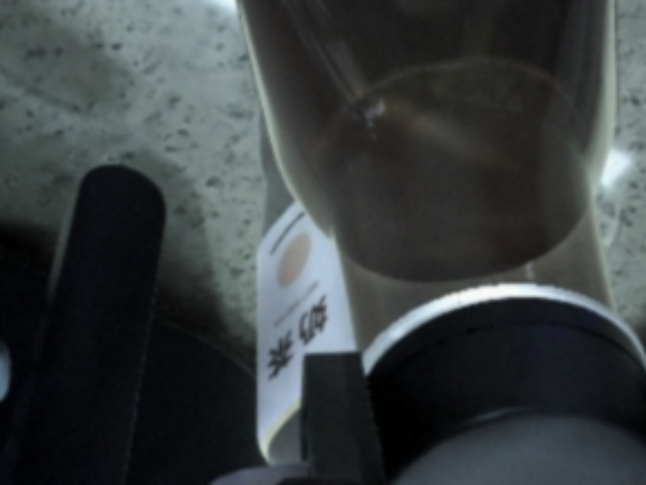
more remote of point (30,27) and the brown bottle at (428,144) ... point (30,27)
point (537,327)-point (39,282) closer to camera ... point (537,327)
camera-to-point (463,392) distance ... 14.9 cm
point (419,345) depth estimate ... 15.8 cm
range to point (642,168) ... 50.4 cm
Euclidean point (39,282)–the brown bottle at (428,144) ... 33.2 cm
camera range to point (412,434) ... 15.0 cm
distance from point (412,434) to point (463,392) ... 0.8 cm
